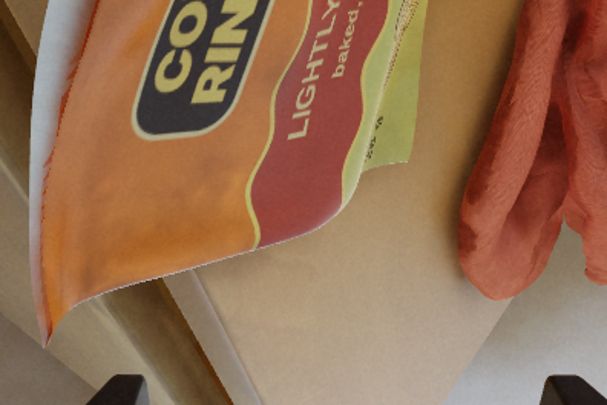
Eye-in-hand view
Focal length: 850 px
* **the point at (558, 312) sideways distance from gripper:** right by 6 inches
* **gripper tip distance to the orange packet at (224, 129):** 3 inches
* **the point at (425, 347) lateral displacement from the gripper axis:** right by 2 inches
